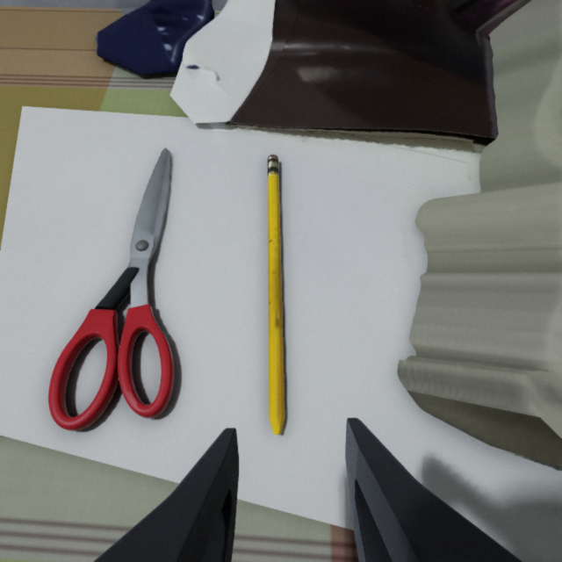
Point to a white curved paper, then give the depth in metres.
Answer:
(234, 54), 0.303 metres

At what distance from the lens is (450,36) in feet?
1.078

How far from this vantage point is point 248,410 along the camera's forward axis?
0.657 ft

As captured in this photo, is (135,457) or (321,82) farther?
(321,82)

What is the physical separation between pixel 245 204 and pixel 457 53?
21.8 centimetres

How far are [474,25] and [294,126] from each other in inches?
7.65

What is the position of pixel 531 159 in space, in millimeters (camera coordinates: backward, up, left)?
(-237, 72, -149)

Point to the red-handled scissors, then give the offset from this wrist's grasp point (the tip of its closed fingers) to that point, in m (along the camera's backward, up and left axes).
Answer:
(145, 319), offset (-0.107, 0.023, 0.077)

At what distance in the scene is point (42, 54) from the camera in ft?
1.138

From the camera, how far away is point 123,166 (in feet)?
0.920

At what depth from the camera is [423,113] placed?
0.285 meters

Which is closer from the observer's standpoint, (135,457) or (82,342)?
(135,457)

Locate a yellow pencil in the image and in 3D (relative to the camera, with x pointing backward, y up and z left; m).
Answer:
(275, 355), at (-0.206, -0.039, 0.003)

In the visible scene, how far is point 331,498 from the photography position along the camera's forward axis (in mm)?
181

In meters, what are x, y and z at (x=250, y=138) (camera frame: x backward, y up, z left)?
(-0.291, 0.104, 0.022)

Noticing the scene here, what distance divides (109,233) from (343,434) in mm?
185

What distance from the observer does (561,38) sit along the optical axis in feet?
0.850

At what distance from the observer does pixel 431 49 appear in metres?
0.320

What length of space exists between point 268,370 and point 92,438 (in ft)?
0.302

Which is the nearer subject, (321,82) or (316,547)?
(316,547)
